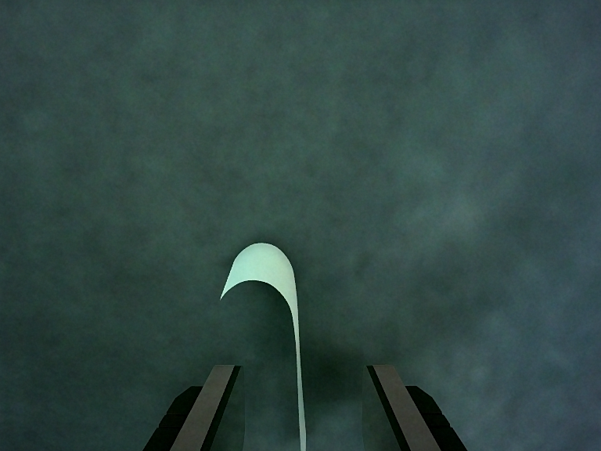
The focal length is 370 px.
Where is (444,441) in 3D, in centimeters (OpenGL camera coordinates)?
(2.7, -4.0, -7.0)

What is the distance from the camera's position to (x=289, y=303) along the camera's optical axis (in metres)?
0.078

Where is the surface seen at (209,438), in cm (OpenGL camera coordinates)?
(-1.6, -3.7, -6.5)

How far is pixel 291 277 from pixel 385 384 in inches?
1.24

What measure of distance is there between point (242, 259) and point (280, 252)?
0.40 inches

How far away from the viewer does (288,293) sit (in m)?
0.080

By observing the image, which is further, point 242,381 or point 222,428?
point 242,381

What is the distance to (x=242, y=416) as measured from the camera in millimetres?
92

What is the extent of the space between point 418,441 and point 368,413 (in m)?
0.026

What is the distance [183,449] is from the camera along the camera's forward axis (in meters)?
0.062

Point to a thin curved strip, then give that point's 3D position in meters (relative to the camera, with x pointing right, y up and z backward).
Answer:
[260,256], at (-0.009, -0.007, -0.084)

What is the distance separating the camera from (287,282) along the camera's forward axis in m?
0.083

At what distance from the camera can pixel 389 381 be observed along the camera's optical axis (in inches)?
3.28

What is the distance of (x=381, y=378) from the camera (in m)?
0.085

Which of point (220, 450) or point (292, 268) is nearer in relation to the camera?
point (220, 450)

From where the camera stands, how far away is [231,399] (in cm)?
7.9

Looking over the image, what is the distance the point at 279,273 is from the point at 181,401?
3.6cm
